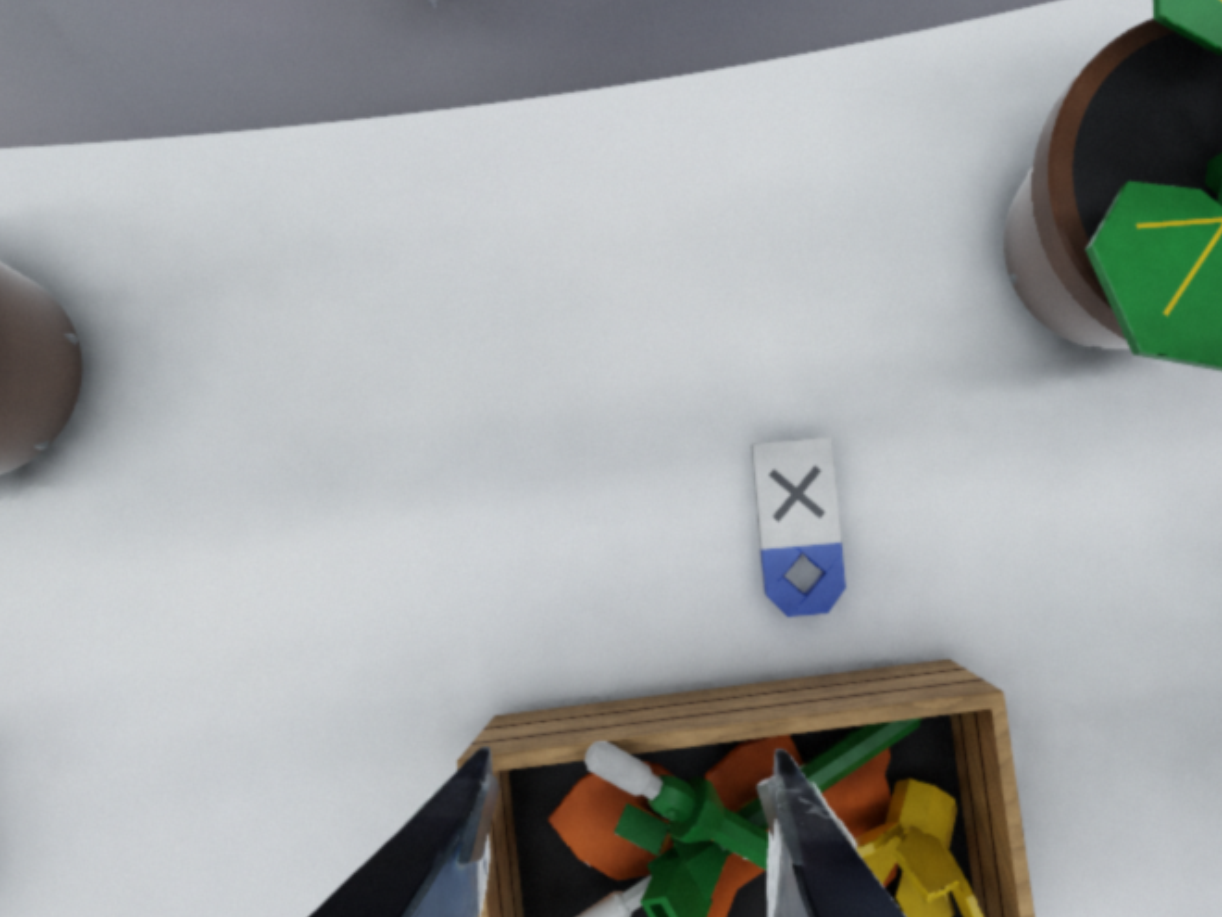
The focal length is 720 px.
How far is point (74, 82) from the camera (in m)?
0.678
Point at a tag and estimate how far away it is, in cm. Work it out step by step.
Pixel: (782, 514)
Opposite edges: (791, 441), (807, 614)
Size in the image = sqrt((807 - 791)^2 + (614 - 441)^2) = 174 px
Physical size ≈ 5.2 cm
Distance = focal length * physical size / size in the image = 720 * 5.2 / 174 = 21.5 cm
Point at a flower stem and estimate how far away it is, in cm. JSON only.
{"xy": [676, 901], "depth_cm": 17.3}
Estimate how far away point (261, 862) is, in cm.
21.1
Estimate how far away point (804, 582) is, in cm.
21.7
